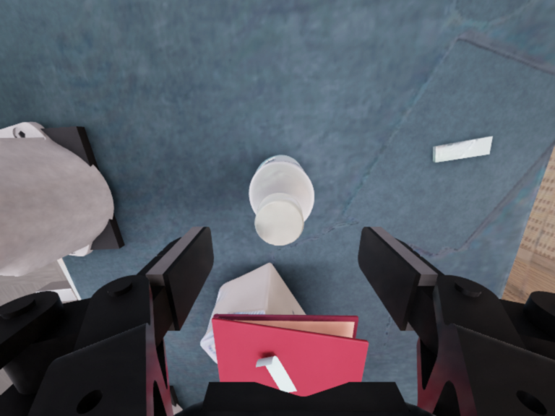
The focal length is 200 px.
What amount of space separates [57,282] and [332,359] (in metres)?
0.550

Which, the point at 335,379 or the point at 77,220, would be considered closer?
the point at 335,379

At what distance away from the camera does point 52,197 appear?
8.55 inches

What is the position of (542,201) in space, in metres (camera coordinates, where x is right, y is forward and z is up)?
(0.923, 0.696, 0.024)

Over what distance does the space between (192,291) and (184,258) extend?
0.050ft

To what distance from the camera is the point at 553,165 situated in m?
0.680

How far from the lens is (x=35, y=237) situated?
0.677ft

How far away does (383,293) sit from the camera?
0.248 feet

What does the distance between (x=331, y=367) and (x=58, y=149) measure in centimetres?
40.3

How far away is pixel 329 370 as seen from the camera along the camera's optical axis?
0.674 feet

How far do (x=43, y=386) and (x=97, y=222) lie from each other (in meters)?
0.322

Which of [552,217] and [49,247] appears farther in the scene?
[552,217]

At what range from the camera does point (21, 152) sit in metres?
0.215

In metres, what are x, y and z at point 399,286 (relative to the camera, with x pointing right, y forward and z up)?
(0.040, 0.065, -0.026)

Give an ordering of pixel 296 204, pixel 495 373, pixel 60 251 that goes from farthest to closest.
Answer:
pixel 60 251 > pixel 296 204 > pixel 495 373

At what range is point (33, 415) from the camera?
0.024m

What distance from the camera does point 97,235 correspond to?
0.290 metres
